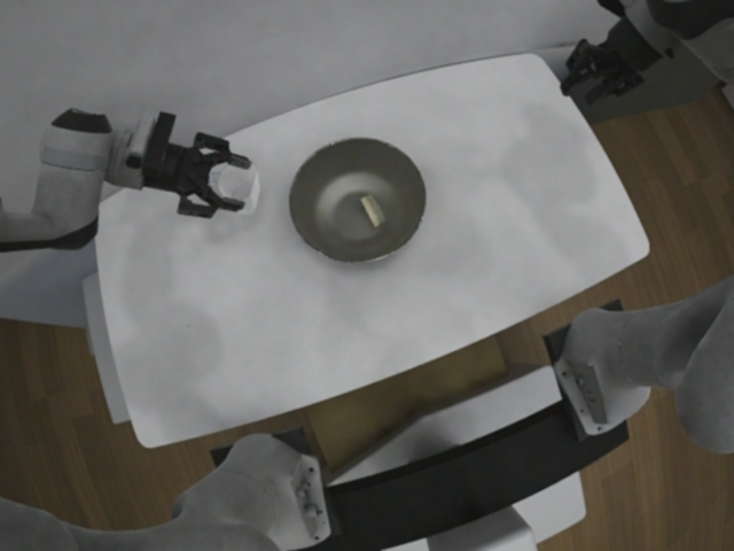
If I'm looking through this camera, how far away is the silver metal container at <318, 181>?
Options: 123.1 cm | 61.0 cm
61.0 cm
Does the gap between the lens and the clear plastic container at <239, 180> exceed 80 cm?
Options: Yes | No
No
please estimate depth for the point at <414, 395>
Options: 347.8 cm | 104.6 cm | 156.1 cm | 233.0 cm
104.6 cm
What distance separates the point at <374, 35> from the camera?
Options: 55.9 cm | 83.2 cm
55.9 cm
Please tell me whether the point at <186, 8> or the point at <613, 200> is farther from the camera.
Options: the point at <186, 8> | the point at <613, 200>
the point at <613, 200>
Has the point at <415, 218> got more than 90 cm of space between it and the camera?
Options: No | Yes
No
Estimate the real-world distance between the point at <414, 395> and the silver metal container at <318, 181>.
Options: 196.1 cm | 119.8 cm | 73.2 cm | 320.9 cm
73.2 cm
What distance is the point at <229, 403> from the camera at?
Options: 28.1 cm | 57.4 cm
57.4 cm
